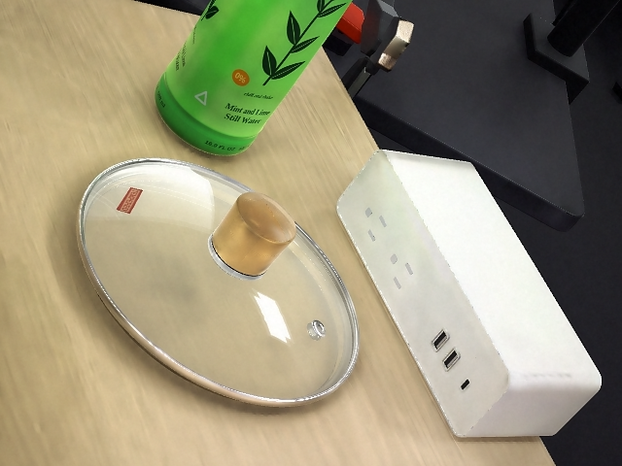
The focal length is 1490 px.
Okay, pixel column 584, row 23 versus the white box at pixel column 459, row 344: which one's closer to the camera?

the white box at pixel column 459, row 344

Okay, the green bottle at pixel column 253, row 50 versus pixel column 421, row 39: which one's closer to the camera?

the green bottle at pixel column 253, row 50

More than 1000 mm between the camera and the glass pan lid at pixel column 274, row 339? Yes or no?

no

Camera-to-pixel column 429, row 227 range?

847 mm

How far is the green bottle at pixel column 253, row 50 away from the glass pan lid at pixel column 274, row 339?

173 mm

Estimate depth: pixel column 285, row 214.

773 mm

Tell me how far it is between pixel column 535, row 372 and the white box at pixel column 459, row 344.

45 mm

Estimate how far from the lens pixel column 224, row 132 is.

866 mm

